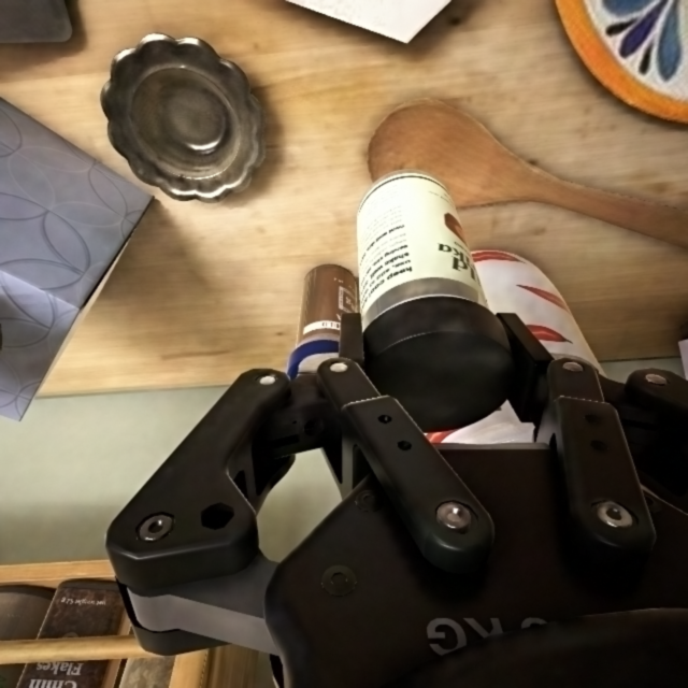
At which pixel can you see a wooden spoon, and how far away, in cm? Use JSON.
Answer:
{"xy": [397, 139], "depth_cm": 29.2}

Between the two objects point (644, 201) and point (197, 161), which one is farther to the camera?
point (644, 201)

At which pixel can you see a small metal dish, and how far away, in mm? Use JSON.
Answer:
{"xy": [192, 153], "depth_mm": 298}

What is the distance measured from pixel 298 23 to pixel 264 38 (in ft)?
0.067

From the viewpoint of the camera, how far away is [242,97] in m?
0.260

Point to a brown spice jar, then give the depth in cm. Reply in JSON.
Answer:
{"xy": [325, 305], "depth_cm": 32.0}

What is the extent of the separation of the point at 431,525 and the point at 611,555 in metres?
0.027

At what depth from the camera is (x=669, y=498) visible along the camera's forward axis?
0.374 feet

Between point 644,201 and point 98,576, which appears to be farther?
point 644,201

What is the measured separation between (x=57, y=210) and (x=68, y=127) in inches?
2.96

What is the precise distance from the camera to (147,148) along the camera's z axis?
281 mm

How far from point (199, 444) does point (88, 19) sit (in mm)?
277

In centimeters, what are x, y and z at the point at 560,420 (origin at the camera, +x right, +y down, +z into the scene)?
(4.5, 1.6, 9.7)

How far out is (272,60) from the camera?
267 mm

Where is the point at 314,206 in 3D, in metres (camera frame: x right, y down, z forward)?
(-0.021, -0.097, 0.329)

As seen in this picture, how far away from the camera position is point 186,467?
8.9 cm

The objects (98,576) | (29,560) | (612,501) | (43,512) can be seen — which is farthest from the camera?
(43,512)

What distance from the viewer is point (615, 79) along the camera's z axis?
0.259m

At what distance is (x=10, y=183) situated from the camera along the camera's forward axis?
243 mm

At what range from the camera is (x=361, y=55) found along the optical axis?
26.6cm
